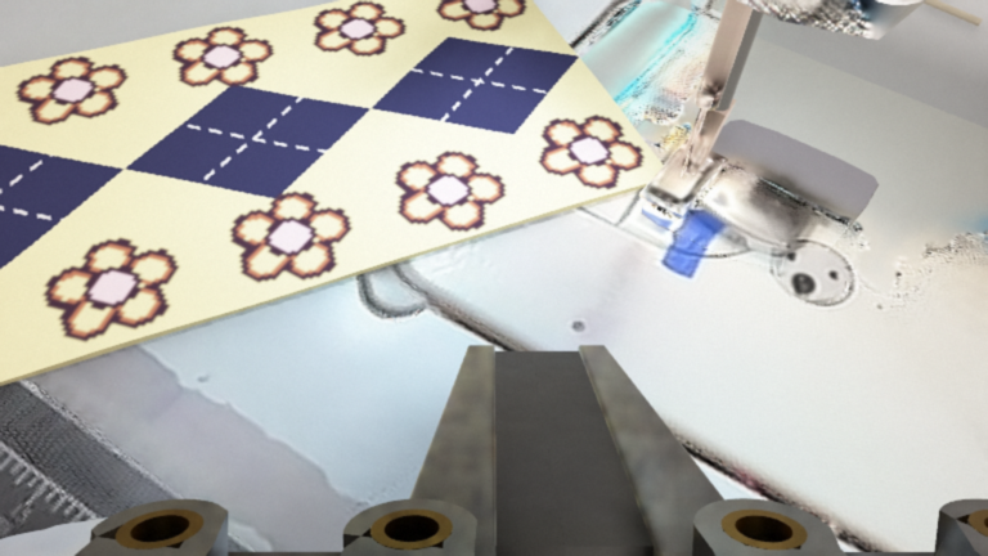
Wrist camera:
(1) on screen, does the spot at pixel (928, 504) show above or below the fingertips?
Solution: below
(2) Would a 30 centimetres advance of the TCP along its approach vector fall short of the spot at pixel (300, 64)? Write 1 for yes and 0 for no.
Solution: 0
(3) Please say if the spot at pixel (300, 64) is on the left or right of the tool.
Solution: left
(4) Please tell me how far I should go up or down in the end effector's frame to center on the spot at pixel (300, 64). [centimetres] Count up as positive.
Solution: +6.7
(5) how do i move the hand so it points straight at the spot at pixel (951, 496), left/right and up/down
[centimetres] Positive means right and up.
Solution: [+10.7, -4.5]
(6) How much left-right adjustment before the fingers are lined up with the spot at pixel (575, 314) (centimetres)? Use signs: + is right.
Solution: +1.6
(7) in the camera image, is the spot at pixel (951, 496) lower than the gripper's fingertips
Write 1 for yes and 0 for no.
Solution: 1
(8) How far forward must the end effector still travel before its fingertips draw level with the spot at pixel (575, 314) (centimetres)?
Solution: 10.0
